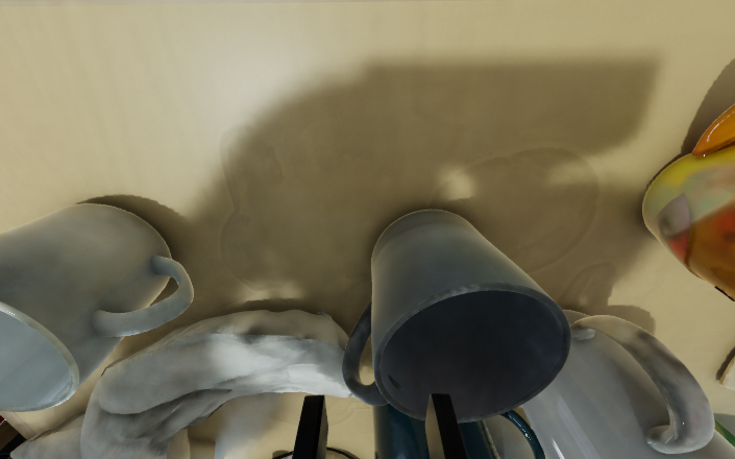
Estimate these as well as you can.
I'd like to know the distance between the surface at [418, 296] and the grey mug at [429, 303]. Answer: 0.6 centimetres
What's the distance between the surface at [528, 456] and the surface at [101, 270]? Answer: 34.7 centimetres
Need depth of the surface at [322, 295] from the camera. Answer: 21.3 centimetres
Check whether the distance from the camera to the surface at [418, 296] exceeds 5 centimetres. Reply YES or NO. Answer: YES
